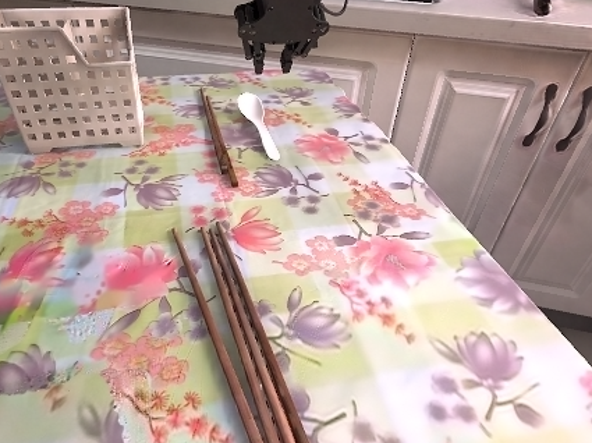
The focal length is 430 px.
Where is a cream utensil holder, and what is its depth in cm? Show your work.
Pixel: (29, 85)
Opposite edges: (55, 8), (66, 146)
Apparent span = √((66 − 55)² + (146 − 8)²) = 138 px
True span ≈ 16.5 cm
Depth = focal length × true span / apparent span = 430 × 16.5 / 138 = 51.4 cm
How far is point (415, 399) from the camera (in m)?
0.31
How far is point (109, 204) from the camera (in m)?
0.47
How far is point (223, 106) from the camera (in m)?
0.68
